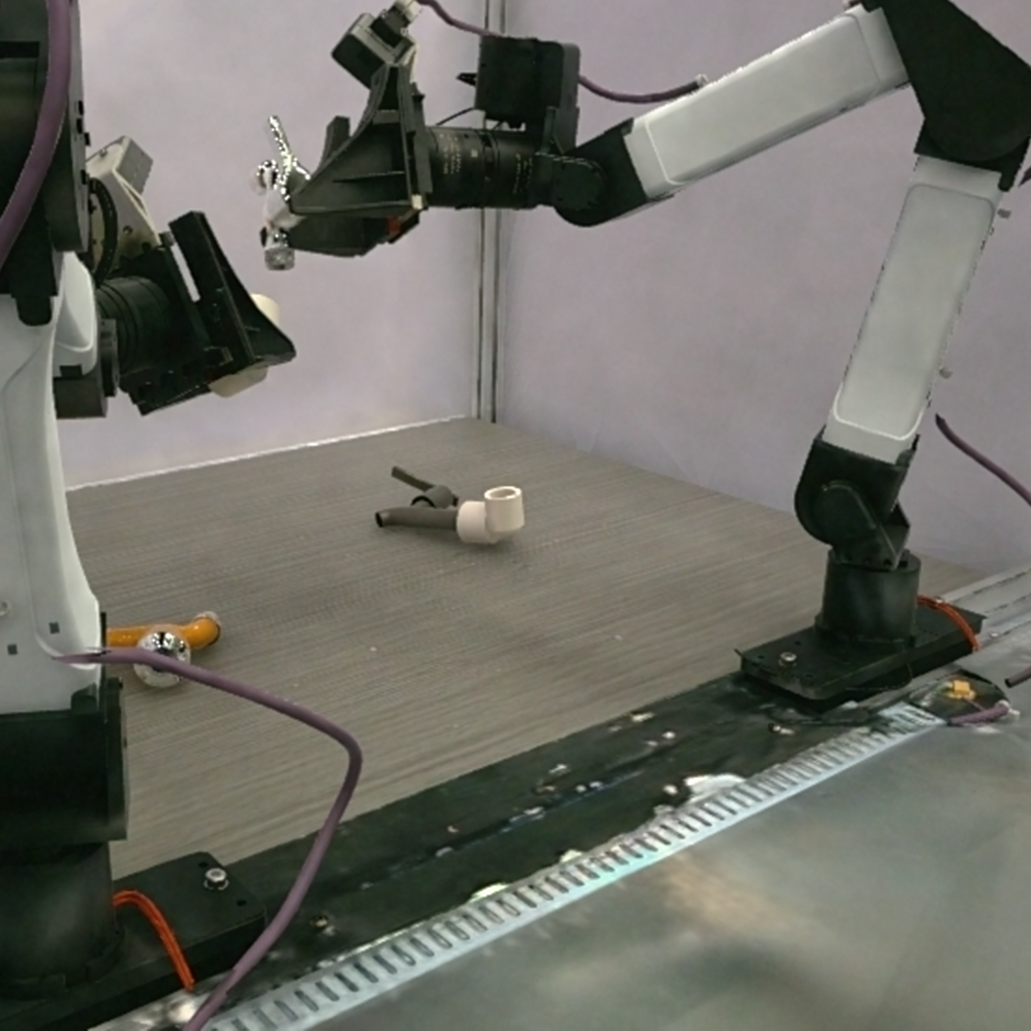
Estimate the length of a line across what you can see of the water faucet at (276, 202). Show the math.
Real size ≈ 9.3 cm
Endpoints: (271, 270), (283, 132)
Apparent size = √((283 - 271)² + (270 - 132)²) = 139 px
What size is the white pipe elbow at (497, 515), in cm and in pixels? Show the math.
Real size ≈ 6.0 cm
Endpoints: (458, 515), (523, 515)
Apparent size = 523 - 458 = 65 px
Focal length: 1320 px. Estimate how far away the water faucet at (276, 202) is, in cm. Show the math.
Distance = focal length × real size / apparent size = 1320 × 9.3 / 139 = 88.3 cm
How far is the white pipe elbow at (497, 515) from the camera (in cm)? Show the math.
Distance = focal length × real size / apparent size = 1320 × 6.0 / 65 = 121.8 cm
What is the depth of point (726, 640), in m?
1.00
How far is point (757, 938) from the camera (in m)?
0.65
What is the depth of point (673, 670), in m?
0.95
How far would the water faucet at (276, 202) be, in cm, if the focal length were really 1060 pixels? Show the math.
Distance = focal length × real size / apparent size = 1060 × 9.3 / 139 = 70.9 cm
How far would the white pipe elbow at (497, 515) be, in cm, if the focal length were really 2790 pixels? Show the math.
Distance = focal length × real size / apparent size = 2790 × 6.0 / 65 = 257.5 cm
